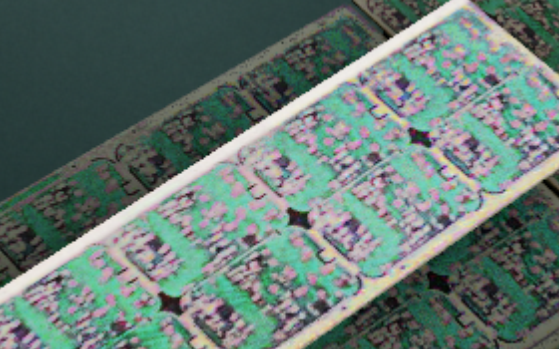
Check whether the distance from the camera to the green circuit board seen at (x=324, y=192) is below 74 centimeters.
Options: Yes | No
No
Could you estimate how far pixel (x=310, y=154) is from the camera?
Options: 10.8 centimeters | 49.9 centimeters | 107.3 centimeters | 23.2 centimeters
107.3 centimeters
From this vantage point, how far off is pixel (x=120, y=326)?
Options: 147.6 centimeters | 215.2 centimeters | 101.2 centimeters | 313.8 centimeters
101.2 centimeters
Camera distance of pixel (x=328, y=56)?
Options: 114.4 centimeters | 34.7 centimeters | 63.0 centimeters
114.4 centimeters
